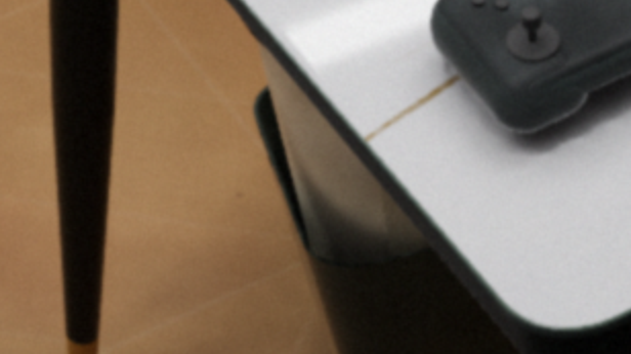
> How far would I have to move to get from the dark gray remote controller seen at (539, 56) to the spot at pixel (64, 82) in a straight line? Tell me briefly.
It's about 0.74 metres.
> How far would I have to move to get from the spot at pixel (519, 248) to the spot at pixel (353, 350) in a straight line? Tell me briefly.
It's about 0.82 metres.
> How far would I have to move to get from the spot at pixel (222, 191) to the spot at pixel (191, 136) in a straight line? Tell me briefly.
It's about 0.07 metres.
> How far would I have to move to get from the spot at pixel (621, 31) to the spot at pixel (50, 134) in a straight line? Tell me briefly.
It's about 1.21 metres.
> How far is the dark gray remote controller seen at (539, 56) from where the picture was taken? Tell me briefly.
Roughly 1.58 metres.
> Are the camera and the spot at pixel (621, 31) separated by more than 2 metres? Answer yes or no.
No
